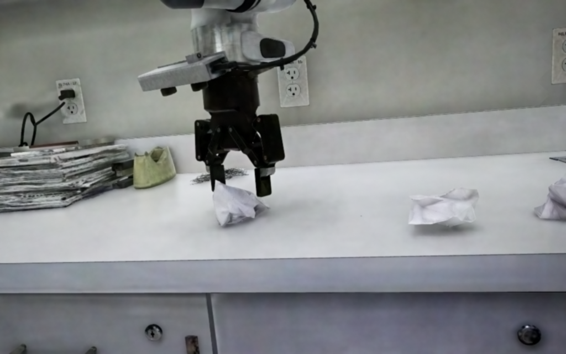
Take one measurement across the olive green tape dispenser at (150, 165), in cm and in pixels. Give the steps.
Physical size: about 7.6 cm
Edges: (147, 152), (156, 185)
Size in the image = sqrt((156 - 147)^2 + (185 - 152)^2) = 34 px
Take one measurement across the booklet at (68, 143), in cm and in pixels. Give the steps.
Physical size: about 22.8 cm
Edges: (13, 150), (113, 139)
Size in the image = sqrt((113 - 13)^2 + (150 - 139)^2) = 101 px
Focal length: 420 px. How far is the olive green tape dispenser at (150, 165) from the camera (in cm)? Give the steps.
Distance from the camera = focal length * physical size / size in the image = 420 * 7.6 / 34 = 93.9 cm
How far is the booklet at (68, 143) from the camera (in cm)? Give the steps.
Distance from the camera = focal length * physical size / size in the image = 420 * 22.8 / 101 = 94.8 cm
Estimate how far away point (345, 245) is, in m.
0.455
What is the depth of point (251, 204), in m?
0.591
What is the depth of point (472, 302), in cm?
43.4
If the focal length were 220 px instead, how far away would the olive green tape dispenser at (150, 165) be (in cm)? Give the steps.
Distance from the camera = focal length * physical size / size in the image = 220 * 7.6 / 34 = 49.2 cm
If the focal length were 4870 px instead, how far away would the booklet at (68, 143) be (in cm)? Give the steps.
Distance from the camera = focal length * physical size / size in the image = 4870 * 22.8 / 101 = 1099.4 cm
